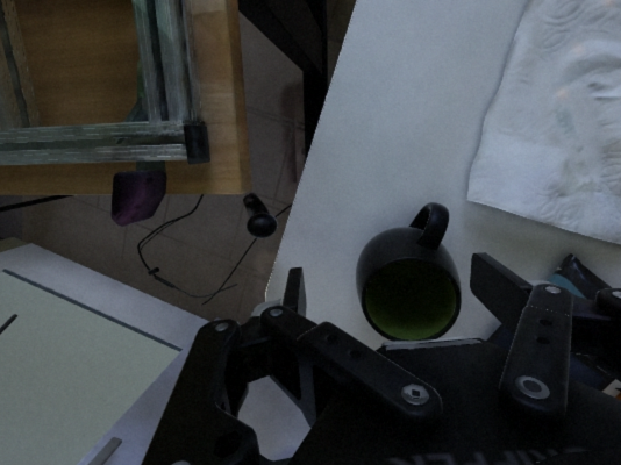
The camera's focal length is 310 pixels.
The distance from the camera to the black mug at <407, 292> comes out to 376mm.
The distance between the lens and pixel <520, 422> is 65mm.
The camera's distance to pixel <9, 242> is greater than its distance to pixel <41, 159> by 1138mm.
